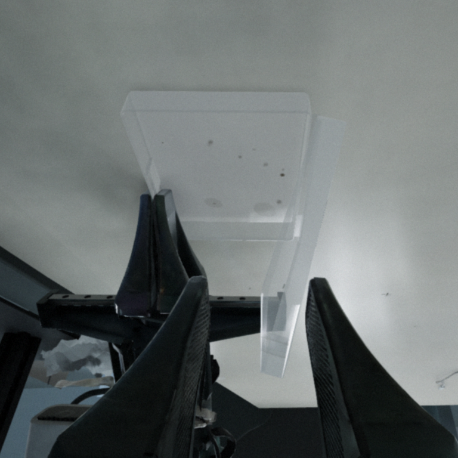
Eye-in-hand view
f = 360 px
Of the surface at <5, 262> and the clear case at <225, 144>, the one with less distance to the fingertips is the clear case.
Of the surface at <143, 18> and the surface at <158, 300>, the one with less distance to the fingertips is the surface at <158, 300>.
